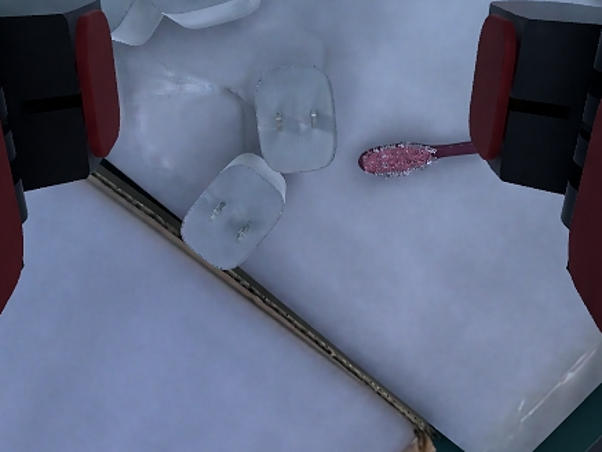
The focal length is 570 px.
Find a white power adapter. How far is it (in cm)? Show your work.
Pixel: (294, 110)
Edges: (291, 64), (301, 172)
Apparent span = sqrt((301 - 291)**2 + (172 - 64)**2) = 108 px
Real span ~ 4.1 cm
Distance = focal length * real span / apparent span = 570 * 4.1 / 108 = 21.6 cm
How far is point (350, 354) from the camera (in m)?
0.28
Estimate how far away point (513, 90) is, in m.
0.13
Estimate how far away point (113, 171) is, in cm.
27.8
